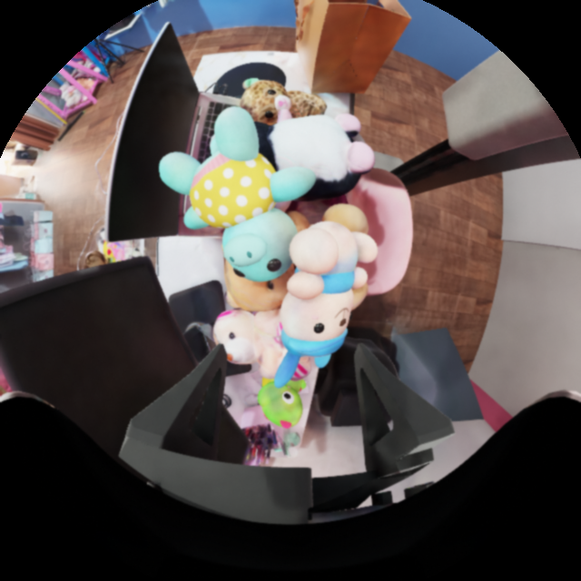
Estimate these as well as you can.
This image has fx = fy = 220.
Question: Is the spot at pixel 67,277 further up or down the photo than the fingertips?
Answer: In the photo, the spot at pixel 67,277 appears further up.

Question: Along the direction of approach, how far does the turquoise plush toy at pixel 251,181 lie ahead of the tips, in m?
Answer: The turquoise plush toy at pixel 251,181 lies ahead of the gripper tips, along the gripper axis, by 0.135 m.

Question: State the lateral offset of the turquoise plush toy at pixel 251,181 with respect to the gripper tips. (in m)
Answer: The sideways correction needed to align the end effector with the turquoise plush toy at pixel 251,181 is 0.038 m left.

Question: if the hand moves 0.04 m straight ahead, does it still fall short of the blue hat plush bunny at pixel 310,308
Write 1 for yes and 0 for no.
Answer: 1

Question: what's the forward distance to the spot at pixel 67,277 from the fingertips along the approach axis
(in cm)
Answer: The approach depth from the fingertips to the spot at pixel 67,277 is about 5.5 cm.

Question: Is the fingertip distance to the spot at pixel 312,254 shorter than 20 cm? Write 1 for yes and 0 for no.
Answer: 1

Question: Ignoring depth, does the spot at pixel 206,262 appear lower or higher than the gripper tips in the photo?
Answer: The spot at pixel 206,262 is higher in the photo.

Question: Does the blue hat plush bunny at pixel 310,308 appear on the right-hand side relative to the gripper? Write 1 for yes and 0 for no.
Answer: 1

